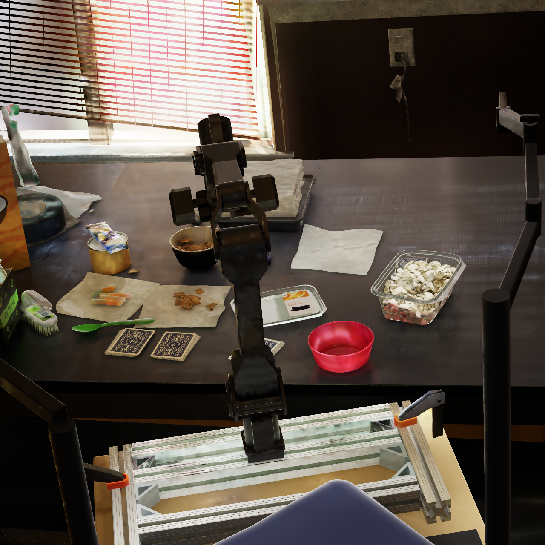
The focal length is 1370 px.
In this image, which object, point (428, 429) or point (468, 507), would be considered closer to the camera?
point (468, 507)

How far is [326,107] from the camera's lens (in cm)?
375.9

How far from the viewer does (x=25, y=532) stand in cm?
262.7

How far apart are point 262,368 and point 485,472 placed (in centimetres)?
43.8

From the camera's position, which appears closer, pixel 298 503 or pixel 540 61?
pixel 298 503

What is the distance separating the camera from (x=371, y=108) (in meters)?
3.745

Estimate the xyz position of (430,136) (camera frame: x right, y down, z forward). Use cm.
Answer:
(43.4, -37.6, 376.6)

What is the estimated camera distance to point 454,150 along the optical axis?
12.400 ft

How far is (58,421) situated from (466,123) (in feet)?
7.376

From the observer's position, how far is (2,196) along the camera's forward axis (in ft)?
9.236

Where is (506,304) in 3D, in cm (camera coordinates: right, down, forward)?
(29.1, 4.0, 170.4)

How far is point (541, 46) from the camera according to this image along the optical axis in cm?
360.5

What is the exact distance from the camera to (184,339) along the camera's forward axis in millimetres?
2588

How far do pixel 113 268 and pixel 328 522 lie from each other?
102.2cm

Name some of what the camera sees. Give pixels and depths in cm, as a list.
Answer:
- paper sheet (81, 295): 277.1 cm
- clear lid (294, 298): 268.4 cm
- white brush (47, 323): 263.7 cm
- clear container (451, 260): 265.0 cm
- white napkin (338, 250): 284.6 cm
- pink bowl (344, 344): 252.4 cm

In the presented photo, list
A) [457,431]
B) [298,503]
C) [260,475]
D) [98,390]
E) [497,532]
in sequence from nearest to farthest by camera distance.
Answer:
[497,532], [298,503], [260,475], [98,390], [457,431]

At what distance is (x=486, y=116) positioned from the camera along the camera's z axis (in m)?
3.720

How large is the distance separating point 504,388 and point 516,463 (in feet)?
3.117
